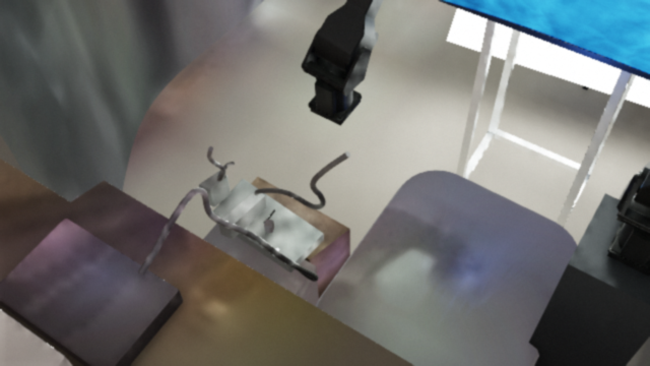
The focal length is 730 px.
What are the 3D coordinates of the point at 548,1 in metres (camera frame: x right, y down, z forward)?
(0.403, -0.326, 1.313)

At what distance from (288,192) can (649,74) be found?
2.066 ft

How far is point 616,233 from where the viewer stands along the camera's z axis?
1.016 metres

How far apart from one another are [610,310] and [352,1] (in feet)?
1.895

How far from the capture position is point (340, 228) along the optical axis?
137.9cm

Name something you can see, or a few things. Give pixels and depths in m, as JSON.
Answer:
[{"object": "thin grey cord", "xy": [150, 256], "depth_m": 1.029}, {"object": "dark case", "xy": [120, 320], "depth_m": 0.991}]

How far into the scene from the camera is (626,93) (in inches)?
66.02

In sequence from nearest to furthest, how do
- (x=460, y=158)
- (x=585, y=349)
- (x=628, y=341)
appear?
(x=628, y=341) < (x=585, y=349) < (x=460, y=158)

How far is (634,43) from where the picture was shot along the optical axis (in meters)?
1.246

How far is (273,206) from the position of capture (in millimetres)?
1382

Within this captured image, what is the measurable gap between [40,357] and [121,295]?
19.0cm

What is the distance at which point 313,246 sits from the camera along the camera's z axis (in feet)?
4.385

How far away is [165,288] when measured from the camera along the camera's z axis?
101.7 centimetres

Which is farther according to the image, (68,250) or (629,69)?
(629,69)

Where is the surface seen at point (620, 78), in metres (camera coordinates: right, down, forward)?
(0.561, -0.198, 1.386)

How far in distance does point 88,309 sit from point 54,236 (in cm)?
13.9

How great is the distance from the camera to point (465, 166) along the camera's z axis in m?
1.848

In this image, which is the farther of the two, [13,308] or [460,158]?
[460,158]
